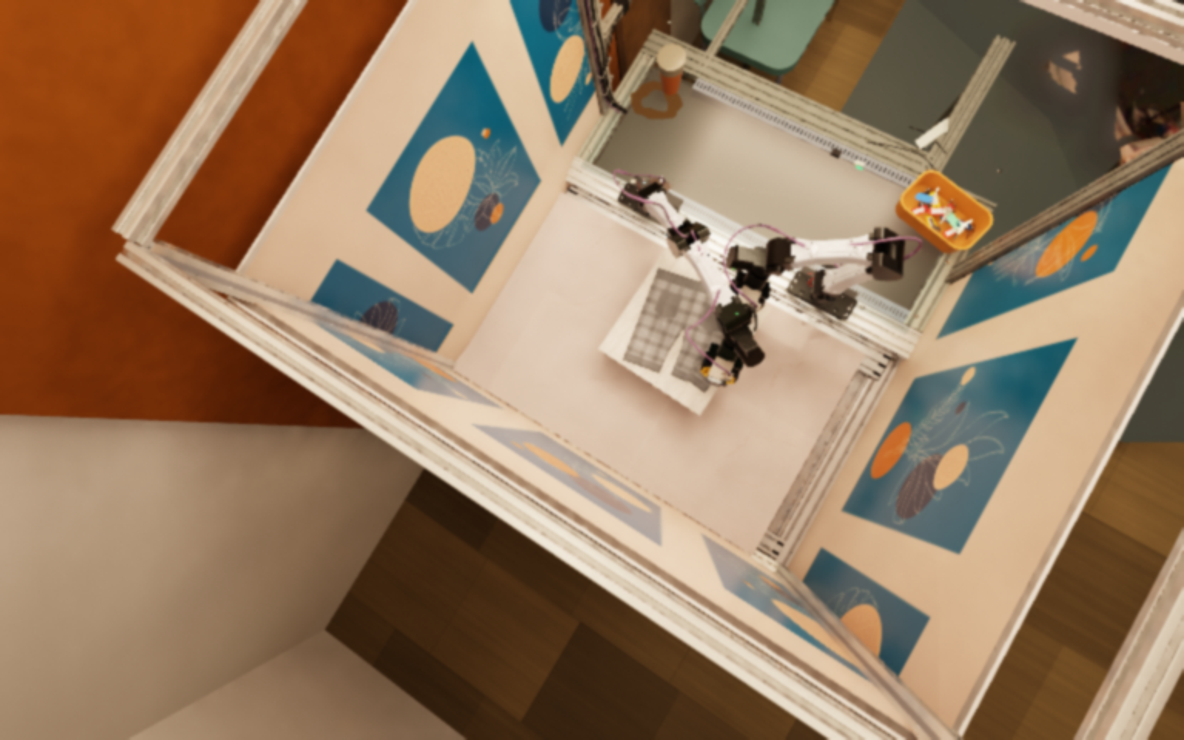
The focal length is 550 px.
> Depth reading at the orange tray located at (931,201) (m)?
1.7 m
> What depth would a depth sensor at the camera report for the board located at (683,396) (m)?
1.6 m
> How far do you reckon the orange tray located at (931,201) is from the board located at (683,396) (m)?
1.0 m
